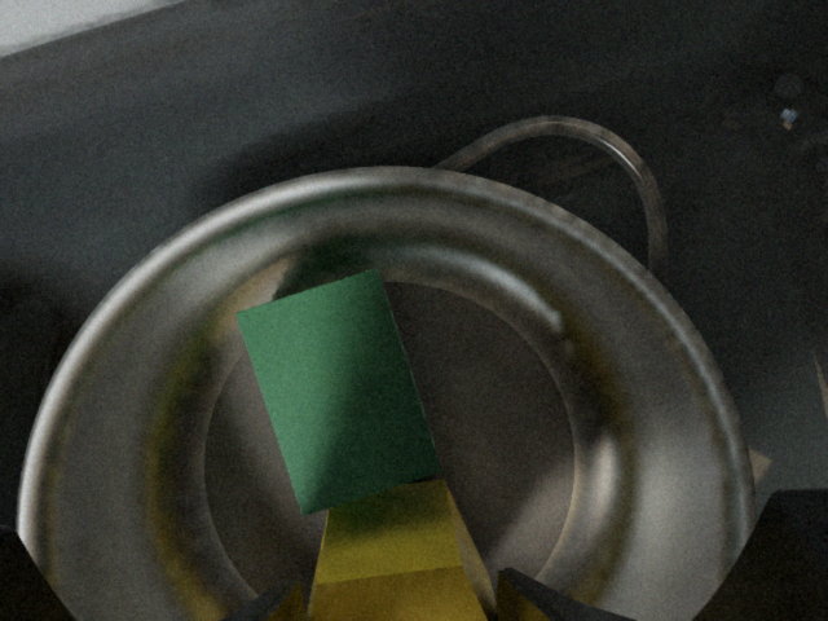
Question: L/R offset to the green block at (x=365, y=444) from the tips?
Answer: 0.2 in left

